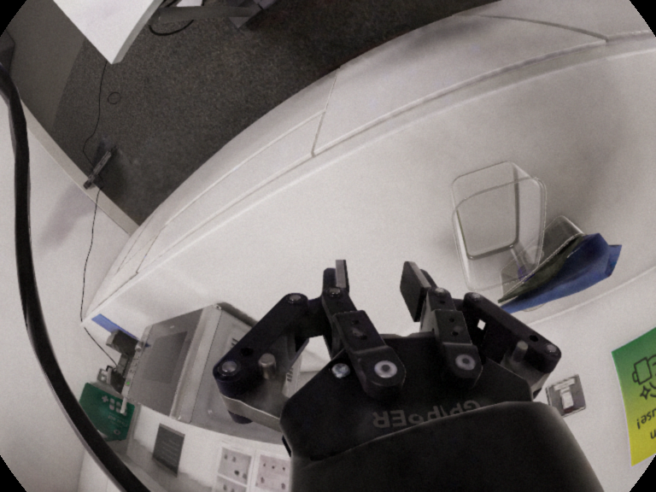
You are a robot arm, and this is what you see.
From the camera, how far is the clear plastic container at x=508, y=203?
A) 39.7 centimeters
B) 27.6 centimeters
B

Distance of the clear plastic container at x=508, y=203 relative to the surface at x=459, y=353?
A) 16.7 centimeters
B) 28.6 centimeters
B

What's the distance to the surface at x=533, y=143 from the camera position?
A) 11.2 centimeters
B) 21.5 centimeters
C) 5.8 centimeters
B

hey which is further back, the surface at x=308, y=346 or the surface at x=77, y=289
A) the surface at x=77, y=289
B) the surface at x=308, y=346
A

